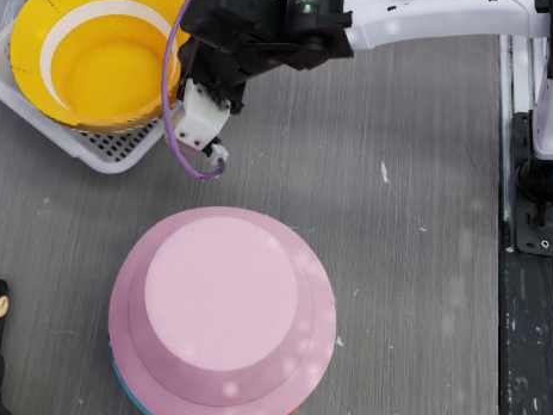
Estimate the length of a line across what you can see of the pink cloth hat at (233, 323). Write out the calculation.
True span ≈ 23.3 cm
Edge pixels: (108, 323), (336, 323)
Apparent span = 336 − 108 = 228 px
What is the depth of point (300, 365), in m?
0.798
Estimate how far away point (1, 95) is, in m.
1.050
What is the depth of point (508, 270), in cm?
104.2
